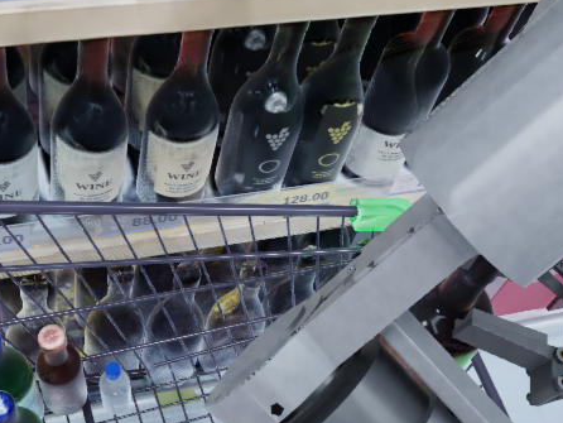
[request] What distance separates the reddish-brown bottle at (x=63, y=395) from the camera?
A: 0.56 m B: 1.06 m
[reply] B: 1.06 m
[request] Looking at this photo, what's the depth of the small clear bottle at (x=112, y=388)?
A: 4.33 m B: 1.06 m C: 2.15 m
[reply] B: 1.06 m
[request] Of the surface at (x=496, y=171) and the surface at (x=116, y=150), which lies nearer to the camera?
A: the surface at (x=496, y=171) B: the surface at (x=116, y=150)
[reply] A: the surface at (x=496, y=171)
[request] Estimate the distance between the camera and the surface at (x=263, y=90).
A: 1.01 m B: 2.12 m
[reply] A: 1.01 m
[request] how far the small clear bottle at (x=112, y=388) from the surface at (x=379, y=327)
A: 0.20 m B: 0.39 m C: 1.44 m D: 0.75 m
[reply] D: 0.75 m
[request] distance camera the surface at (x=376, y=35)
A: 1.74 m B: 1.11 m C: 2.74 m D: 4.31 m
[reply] B: 1.11 m
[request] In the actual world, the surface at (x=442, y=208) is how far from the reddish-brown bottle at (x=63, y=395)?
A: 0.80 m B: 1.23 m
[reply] A: 0.80 m
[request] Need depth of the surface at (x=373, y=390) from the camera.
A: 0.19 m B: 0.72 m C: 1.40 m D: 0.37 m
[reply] D: 0.37 m
